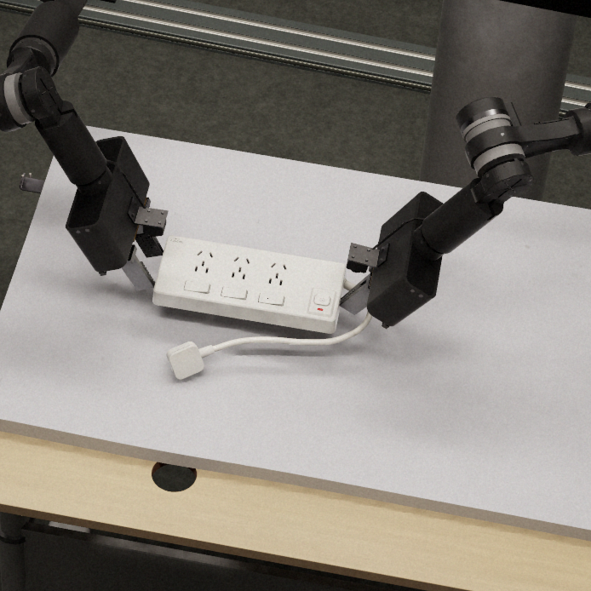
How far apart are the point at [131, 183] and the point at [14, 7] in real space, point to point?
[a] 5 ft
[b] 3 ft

[a] 5 ft

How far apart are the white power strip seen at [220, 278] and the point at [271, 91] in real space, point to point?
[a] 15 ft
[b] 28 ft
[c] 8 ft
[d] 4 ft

[d] 4 ft

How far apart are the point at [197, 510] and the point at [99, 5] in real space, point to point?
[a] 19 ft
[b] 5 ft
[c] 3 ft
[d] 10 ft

[b] 5 ft

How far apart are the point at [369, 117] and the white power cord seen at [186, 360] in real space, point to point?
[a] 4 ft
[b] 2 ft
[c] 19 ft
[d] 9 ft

[a] 4 ft

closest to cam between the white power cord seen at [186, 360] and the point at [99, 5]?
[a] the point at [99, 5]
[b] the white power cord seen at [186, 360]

[b] the white power cord seen at [186, 360]

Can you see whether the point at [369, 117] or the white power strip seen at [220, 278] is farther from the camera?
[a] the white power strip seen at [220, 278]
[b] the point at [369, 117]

[b] the point at [369, 117]

